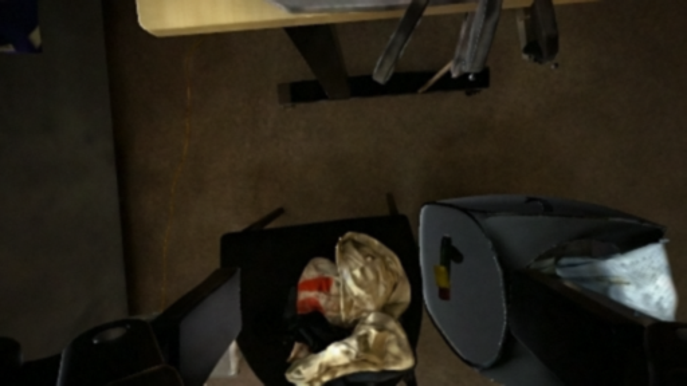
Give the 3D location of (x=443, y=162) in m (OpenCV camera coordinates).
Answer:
(0.368, -0.111, 1.085)

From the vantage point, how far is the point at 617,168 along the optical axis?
1038 millimetres

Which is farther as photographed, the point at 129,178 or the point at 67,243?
the point at 129,178

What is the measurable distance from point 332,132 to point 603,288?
0.873 meters

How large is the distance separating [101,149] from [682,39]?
77.47 inches

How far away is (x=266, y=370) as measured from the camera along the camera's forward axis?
71.5 centimetres

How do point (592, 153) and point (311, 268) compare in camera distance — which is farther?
point (592, 153)

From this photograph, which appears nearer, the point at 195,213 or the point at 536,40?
the point at 536,40

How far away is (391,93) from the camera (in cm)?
96.1

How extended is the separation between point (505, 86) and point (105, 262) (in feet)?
4.950

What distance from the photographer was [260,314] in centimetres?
67.3

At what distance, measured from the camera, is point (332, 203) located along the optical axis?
3.727ft

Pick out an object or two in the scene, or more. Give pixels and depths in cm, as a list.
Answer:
- light blue cloth (623, 279): 56.4 cm
- dark crumpled cloth (311, 323): 55.2 cm
- beige cloth (381, 282): 59.4 cm

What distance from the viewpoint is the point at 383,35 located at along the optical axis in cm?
104.9

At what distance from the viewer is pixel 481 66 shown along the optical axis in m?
0.340

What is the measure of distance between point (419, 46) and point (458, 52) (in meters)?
0.727

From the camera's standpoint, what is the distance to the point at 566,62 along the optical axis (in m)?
1.012

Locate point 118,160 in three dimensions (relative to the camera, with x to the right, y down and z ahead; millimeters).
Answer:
(-905, -132, 1186)
